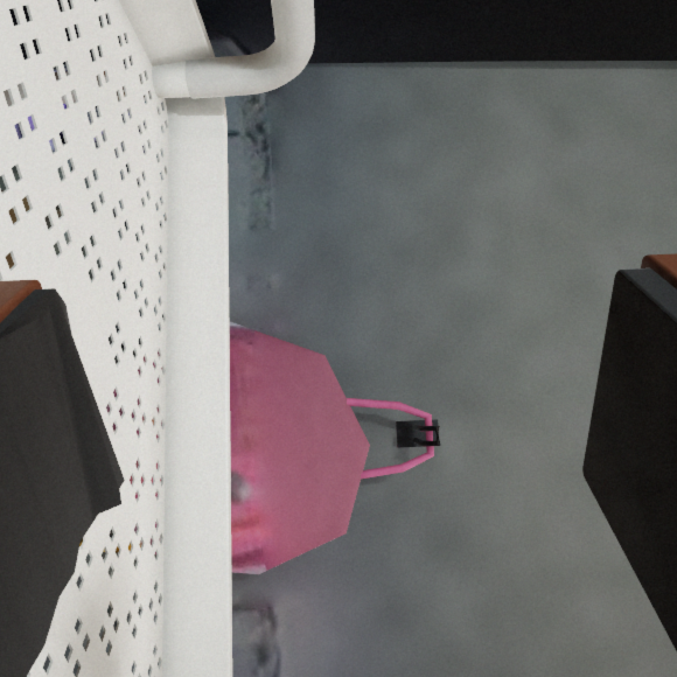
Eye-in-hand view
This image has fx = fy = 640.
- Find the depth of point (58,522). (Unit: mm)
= 61
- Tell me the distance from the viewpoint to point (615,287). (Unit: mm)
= 63
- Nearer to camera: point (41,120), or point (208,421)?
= point (41,120)
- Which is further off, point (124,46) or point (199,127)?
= point (199,127)
